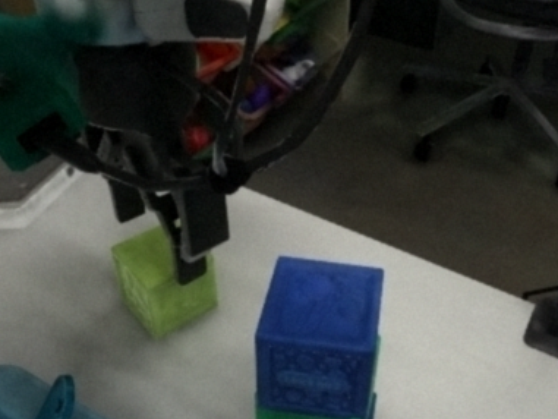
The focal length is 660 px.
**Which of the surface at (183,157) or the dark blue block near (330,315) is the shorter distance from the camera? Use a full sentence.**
Of the two, the surface at (183,157) and the dark blue block near (330,315), the one nearest the camera is the dark blue block near (330,315).

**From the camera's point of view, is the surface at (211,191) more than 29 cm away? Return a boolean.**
True

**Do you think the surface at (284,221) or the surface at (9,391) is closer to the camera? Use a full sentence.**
Weighing the surface at (284,221) against the surface at (9,391) for camera distance, the nearer is the surface at (9,391).

